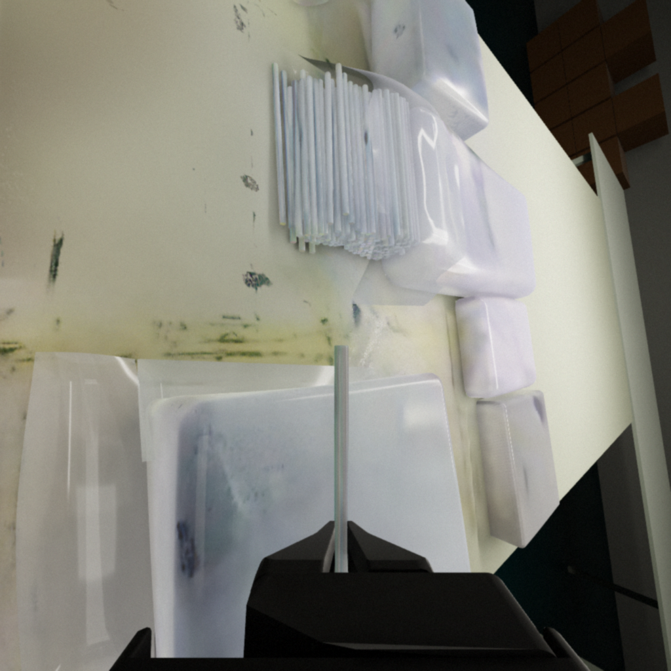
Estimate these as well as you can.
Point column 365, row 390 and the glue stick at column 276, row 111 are 36.1 cm apart.
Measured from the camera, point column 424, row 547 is 23.0 cm away.
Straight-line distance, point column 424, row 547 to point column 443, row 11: 72.5 cm.
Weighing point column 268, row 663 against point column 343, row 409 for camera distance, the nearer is point column 268, row 663.
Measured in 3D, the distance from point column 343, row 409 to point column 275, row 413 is 3.8 cm.
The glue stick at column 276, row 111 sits 36.5 cm from the camera.
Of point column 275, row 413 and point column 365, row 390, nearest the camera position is point column 275, row 413.
